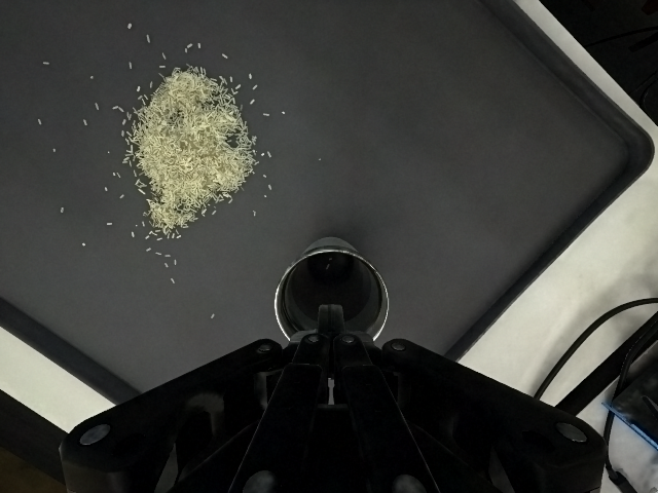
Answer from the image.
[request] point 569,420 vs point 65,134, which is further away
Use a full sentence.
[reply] In terms of distance to the camera, between point 569,420 and point 65,134 the larger belongs to point 65,134.
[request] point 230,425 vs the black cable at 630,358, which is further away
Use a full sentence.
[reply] In terms of distance to the camera, between point 230,425 and the black cable at 630,358 the larger belongs to the black cable at 630,358.
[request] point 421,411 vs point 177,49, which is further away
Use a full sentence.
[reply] In terms of distance to the camera, between point 421,411 and point 177,49 the larger belongs to point 177,49.
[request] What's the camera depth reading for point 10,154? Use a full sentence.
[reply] Looking through the camera, point 10,154 is about 28.4 cm away.
